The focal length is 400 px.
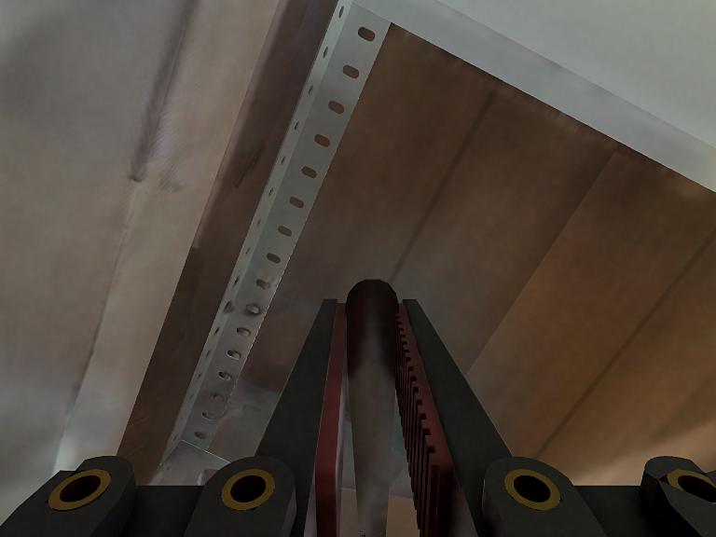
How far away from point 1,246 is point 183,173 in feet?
0.383

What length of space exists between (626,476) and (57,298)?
489mm

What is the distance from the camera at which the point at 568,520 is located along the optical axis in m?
0.043

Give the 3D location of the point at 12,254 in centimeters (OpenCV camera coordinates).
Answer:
(-21.5, -0.9, 25.0)

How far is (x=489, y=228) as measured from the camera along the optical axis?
12.60 inches

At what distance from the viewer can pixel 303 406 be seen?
0.231ft

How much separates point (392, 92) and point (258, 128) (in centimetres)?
10.7

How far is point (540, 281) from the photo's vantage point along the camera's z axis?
328mm

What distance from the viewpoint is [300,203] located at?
12.95 inches

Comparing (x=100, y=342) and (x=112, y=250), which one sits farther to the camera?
(x=100, y=342)

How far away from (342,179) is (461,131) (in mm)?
97

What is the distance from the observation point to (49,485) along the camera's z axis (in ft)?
0.156

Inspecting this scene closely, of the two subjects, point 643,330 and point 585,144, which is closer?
point 585,144

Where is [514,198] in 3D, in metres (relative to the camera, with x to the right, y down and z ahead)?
(0.121, -0.055, 0.311)

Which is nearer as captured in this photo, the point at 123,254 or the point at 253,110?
the point at 123,254

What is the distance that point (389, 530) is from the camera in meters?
0.213

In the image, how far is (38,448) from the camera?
294 mm
